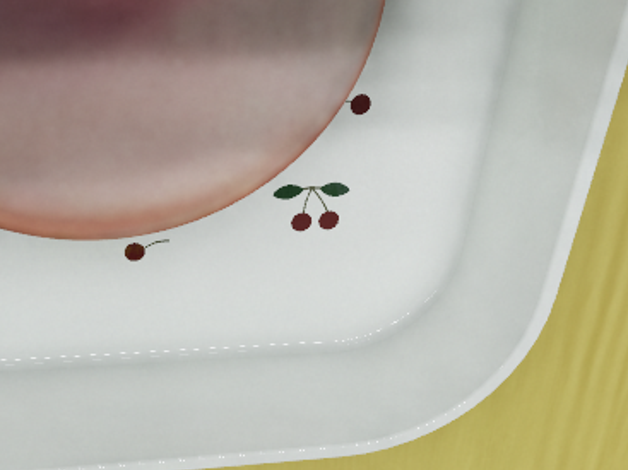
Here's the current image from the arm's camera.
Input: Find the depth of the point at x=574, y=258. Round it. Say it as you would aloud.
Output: Eighteen centimetres.
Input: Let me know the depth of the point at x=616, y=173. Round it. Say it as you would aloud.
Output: Seventeen centimetres.
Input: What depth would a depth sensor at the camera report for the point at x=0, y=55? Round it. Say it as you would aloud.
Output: Twelve centimetres.
